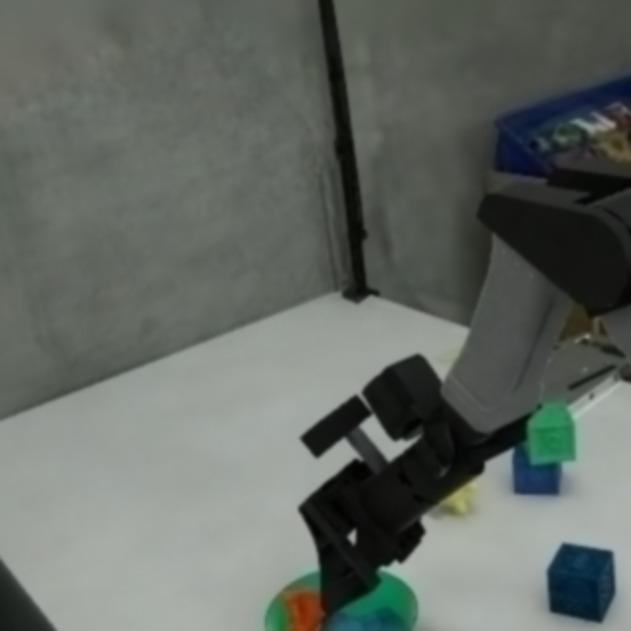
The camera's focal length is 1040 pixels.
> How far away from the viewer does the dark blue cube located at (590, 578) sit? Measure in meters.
Roughly 1.07 meters
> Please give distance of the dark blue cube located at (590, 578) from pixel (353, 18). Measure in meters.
Roughly 1.37 meters
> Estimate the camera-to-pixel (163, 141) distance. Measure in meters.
Roughly 1.82 meters
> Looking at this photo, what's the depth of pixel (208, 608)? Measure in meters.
Roughly 1.19 meters
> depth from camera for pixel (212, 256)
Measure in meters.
Roughly 1.93 meters
